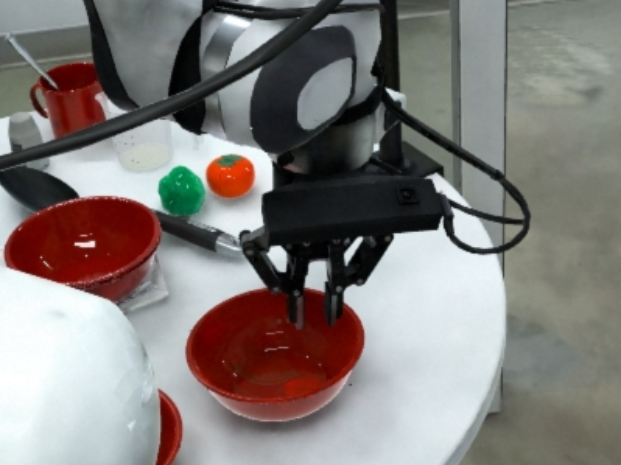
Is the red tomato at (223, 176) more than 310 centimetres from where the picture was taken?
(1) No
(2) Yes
1
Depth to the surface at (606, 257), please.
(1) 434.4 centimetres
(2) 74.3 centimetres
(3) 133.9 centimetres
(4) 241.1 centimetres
4
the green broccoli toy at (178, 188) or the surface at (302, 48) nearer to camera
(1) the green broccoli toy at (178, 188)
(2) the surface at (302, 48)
2
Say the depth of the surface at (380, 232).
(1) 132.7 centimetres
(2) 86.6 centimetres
2
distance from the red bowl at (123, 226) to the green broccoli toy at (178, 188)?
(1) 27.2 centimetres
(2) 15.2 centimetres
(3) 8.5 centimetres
3
